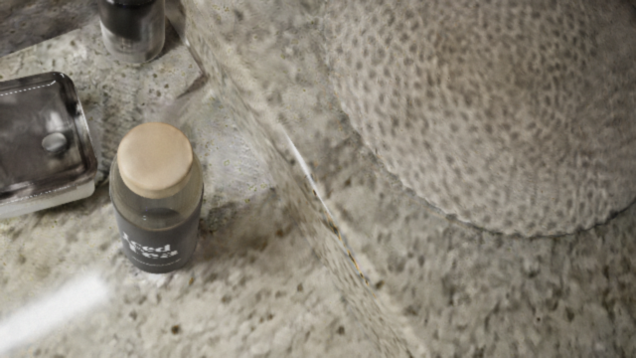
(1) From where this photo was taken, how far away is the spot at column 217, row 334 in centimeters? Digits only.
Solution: 61.8
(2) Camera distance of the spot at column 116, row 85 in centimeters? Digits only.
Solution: 68.7
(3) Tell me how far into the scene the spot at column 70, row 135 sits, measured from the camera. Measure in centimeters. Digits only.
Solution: 58.2
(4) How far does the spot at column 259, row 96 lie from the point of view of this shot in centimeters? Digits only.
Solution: 59.3
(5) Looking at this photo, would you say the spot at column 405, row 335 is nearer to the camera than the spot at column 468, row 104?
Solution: yes
